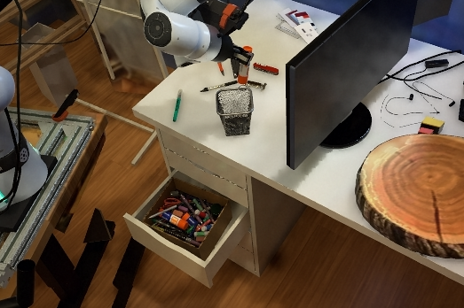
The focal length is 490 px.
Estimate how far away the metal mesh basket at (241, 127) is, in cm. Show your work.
Real size ≈ 9.7 cm
Opposite edges: (217, 113), (253, 110)
Size in the image = √((253 - 217)² + (113 - 110)²) = 36 px
Distance from the camera = focal length × real size / size in the image = 490 × 9.7 / 36 = 132.0 cm
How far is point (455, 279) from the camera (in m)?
1.104
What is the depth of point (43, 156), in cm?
125.6
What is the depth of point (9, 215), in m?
1.138
